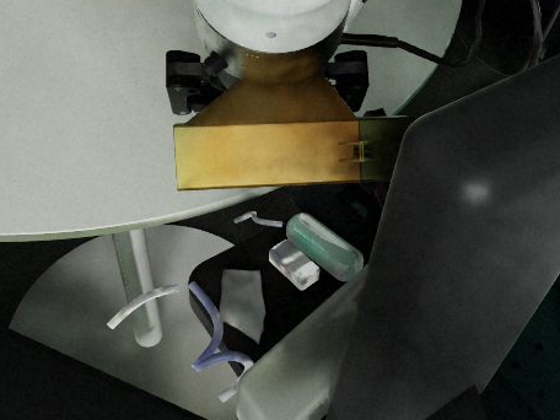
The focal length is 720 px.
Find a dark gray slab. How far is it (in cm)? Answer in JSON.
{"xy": [475, 247], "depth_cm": 25.6}
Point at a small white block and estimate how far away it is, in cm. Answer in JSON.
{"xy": [297, 275], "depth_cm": 52.3}
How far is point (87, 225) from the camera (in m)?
0.569
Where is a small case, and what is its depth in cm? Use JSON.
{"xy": [338, 257], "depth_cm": 53.4}
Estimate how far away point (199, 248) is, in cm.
181.3
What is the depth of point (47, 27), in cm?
70.7
